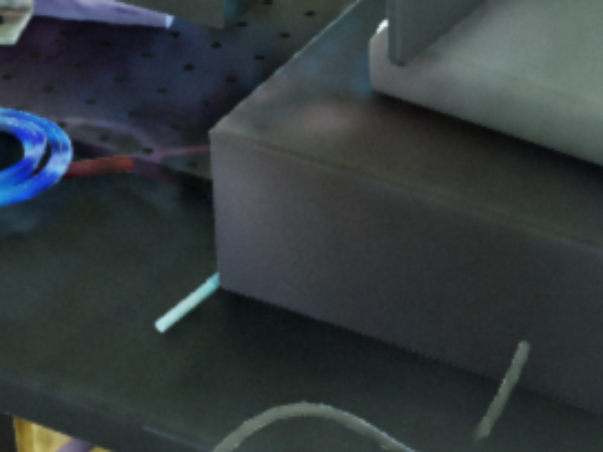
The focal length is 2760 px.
Operator: how far away is point (278, 313) from the camera in this shot
Robot: 121.9 centimeters.
Operator: Estimate the true distance between point (278, 313) and point (284, 25).
Robot: 24.2 centimeters.
Operator: What's the depth of point (590, 5) in this frame?
Robot: 120.2 centimeters.
Operator: What distance separates point (284, 25) from the camera?
Robot: 141.6 centimeters.
Operator: distance from camera to point (513, 324)?
Robot: 114.6 centimeters.
